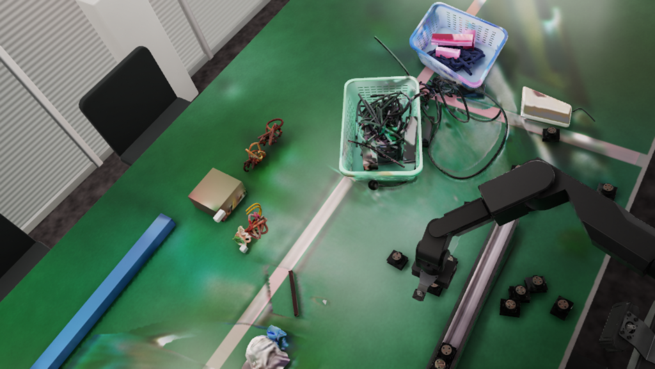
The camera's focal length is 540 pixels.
Which sits further from the lens, the long rail at pixel x=490, y=255 or the long blue bar at pixel x=157, y=228?
The long blue bar

How much distance separates the camera from the black cords at pixel x=380, y=138 in m?
1.79 m

The white block at pixel x=551, y=114 — depth in m?
1.81 m

point x=464, y=229 or the blue basket at pixel x=477, y=73 nearer to camera
Point x=464, y=229

